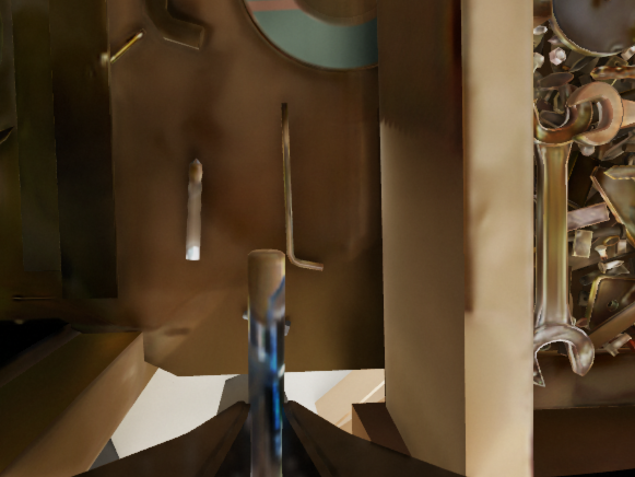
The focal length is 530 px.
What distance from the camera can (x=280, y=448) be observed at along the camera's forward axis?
0.101 meters

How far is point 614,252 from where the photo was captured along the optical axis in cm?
24.9

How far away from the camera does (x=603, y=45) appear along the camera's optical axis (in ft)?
0.731

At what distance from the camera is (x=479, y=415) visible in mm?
147

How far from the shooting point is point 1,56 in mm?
244

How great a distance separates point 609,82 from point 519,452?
6.47 inches

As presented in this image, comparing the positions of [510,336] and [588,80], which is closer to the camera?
[510,336]

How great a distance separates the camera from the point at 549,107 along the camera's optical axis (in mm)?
237

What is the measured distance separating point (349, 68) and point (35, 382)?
19.3cm

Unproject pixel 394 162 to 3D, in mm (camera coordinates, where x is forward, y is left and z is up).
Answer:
(226, -31, 32)

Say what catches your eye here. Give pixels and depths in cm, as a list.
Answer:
- long flat dark bar (83, 187): 25.0 cm
- dark disc (590, 30): 22.2 cm

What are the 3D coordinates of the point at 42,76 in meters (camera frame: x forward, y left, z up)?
(0.245, 0.135, 0.079)

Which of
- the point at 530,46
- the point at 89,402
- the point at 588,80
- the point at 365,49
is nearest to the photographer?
the point at 530,46

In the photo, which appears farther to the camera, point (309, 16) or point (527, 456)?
point (309, 16)

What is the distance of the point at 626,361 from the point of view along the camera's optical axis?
0.835ft

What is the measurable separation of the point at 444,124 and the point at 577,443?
5.94 inches

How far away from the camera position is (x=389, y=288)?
24.3cm

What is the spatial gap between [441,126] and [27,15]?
0.683 ft
